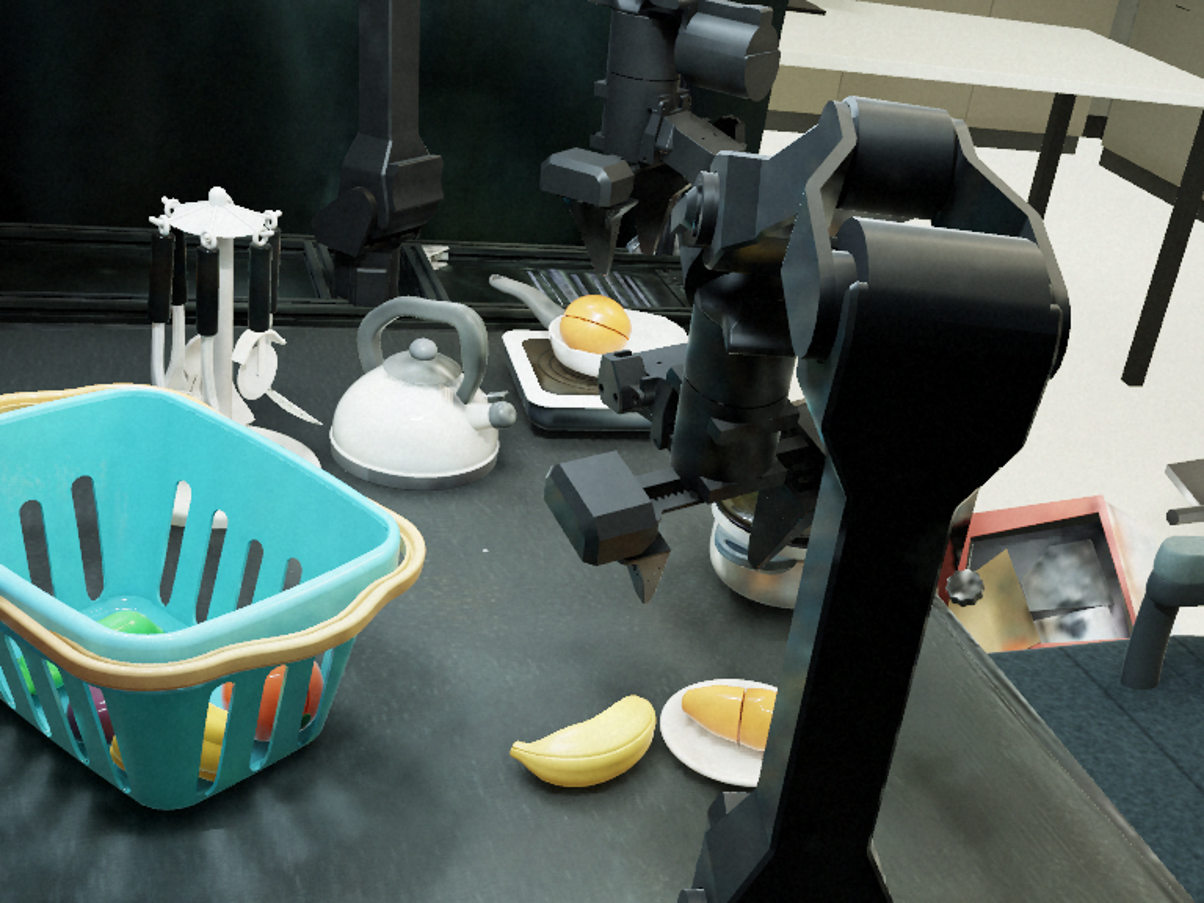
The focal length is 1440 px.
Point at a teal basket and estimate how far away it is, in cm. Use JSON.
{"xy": [292, 522], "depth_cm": 80.2}
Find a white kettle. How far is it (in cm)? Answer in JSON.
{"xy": [395, 413], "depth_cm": 104.0}
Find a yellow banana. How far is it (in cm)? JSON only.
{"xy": [613, 750], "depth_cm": 79.1}
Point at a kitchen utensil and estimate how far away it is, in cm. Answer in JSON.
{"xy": [165, 254], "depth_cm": 91.4}
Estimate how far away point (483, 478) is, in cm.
108.6
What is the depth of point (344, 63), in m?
1.420
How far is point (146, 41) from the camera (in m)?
1.303
